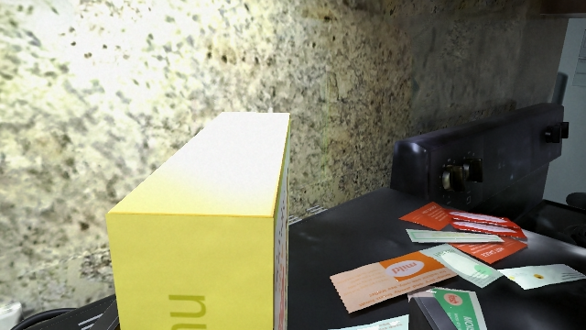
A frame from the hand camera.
Operator: Tell me how far into the scene the point at x=206, y=146 sits, measured from the camera. Use millimetres. Answer in JSON.
Robot: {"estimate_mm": 143}
Operator: Tell me how far into the scene the point at x=437, y=246 sits, measured from the camera. Use millimetres. Answer in JSON.
Robot: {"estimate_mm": 409}
Operator: Tell me how far into the scene the stove knob at x=471, y=170 sits, measured from the camera. Use millimetres. Answer in JSON.
Robot: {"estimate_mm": 674}
Operator: Tell me how far into the scene the packet at x=375, y=279 sits, measured from the camera. Use millimetres. Answer in JSON.
Robot: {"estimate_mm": 344}
